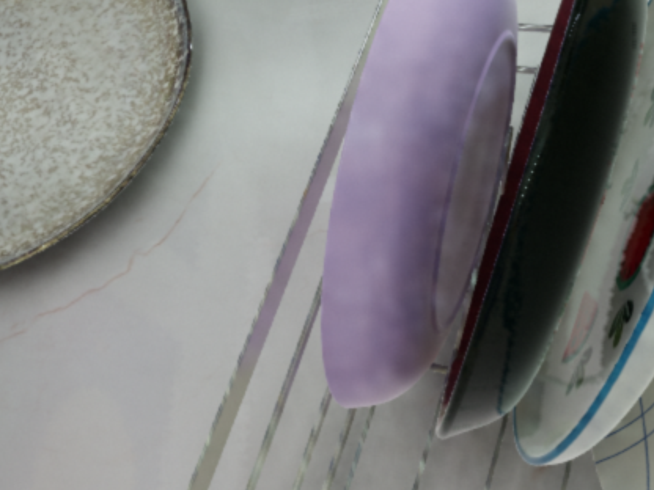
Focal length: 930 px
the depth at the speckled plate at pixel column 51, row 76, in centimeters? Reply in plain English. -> The camera sees the speckled plate at pixel column 51, row 76 at a depth of 63.6cm.
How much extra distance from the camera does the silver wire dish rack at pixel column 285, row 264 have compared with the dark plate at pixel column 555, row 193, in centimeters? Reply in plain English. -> From the viewpoint, the silver wire dish rack at pixel column 285, row 264 is farther than the dark plate at pixel column 555, row 193 by approximately 11.3cm.
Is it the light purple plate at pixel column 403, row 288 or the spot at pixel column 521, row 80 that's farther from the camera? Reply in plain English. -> Of the light purple plate at pixel column 403, row 288 and the spot at pixel column 521, row 80, the one farther from the camera is the spot at pixel column 521, row 80.
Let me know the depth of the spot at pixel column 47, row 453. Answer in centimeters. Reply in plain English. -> From the look of it, the spot at pixel column 47, row 453 is 50.8cm from the camera.
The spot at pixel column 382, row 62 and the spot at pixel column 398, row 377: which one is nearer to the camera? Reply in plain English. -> Of the spot at pixel column 382, row 62 and the spot at pixel column 398, row 377, nearest the camera position is the spot at pixel column 382, row 62.
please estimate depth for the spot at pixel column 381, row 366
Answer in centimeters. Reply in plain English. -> From where the picture was taken, the spot at pixel column 381, row 366 is about 33.4cm away.
